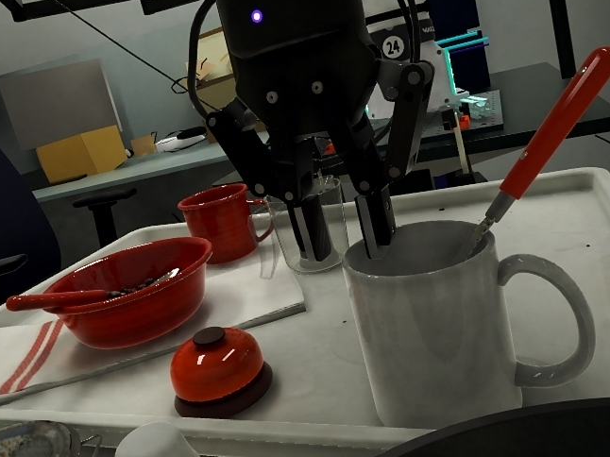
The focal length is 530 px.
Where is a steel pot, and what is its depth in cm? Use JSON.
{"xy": [73, 433], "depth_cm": 30.5}
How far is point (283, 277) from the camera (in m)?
0.540
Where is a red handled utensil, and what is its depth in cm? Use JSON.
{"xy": [533, 161], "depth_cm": 26.7}
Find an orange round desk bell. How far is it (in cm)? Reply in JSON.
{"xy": [218, 384], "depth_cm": 33.6}
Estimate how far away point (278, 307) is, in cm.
46.7
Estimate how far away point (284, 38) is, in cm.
25.4
